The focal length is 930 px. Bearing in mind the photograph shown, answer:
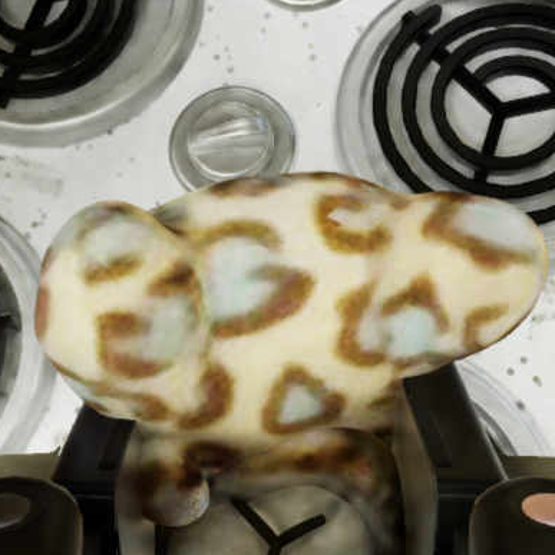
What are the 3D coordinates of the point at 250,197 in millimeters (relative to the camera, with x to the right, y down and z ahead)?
(-3, -8, 96)

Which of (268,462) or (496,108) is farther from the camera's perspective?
(496,108)

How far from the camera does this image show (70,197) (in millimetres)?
388

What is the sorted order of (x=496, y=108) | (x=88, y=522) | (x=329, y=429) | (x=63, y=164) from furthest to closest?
(x=63, y=164), (x=496, y=108), (x=329, y=429), (x=88, y=522)

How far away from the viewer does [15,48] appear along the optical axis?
0.395m

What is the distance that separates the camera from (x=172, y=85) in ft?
1.299

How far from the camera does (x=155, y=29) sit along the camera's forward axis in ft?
1.304

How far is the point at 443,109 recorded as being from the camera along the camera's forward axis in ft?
1.194

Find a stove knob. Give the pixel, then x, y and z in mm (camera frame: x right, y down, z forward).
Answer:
(247, 139), at (-12, -55, 370)

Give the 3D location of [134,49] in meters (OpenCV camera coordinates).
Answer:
(-0.062, -0.099, 0.396)

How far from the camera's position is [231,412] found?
94mm

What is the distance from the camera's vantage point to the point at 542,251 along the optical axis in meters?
0.091

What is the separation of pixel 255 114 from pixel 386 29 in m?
0.065

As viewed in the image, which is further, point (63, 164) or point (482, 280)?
point (63, 164)

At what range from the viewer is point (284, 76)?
39.2 cm

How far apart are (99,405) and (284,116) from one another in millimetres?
305

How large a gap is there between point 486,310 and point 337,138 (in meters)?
0.291

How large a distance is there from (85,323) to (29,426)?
29.7 cm
